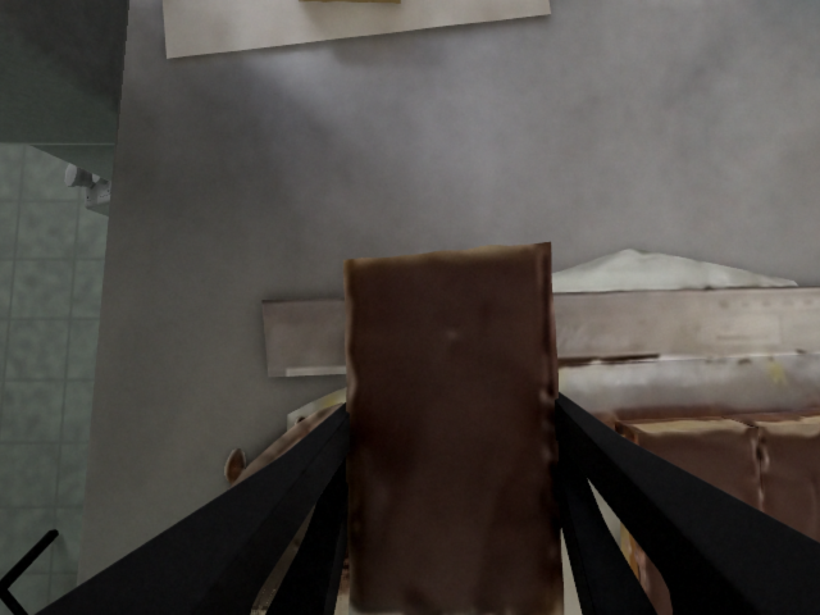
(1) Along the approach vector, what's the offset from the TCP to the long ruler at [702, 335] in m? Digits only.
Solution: 0.070
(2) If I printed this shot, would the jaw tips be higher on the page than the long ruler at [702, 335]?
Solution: no
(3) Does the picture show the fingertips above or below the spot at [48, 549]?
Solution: above
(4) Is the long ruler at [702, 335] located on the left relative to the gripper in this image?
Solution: no
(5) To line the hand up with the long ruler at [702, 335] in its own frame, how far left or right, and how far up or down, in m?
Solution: right: 0.126, down: 0.019
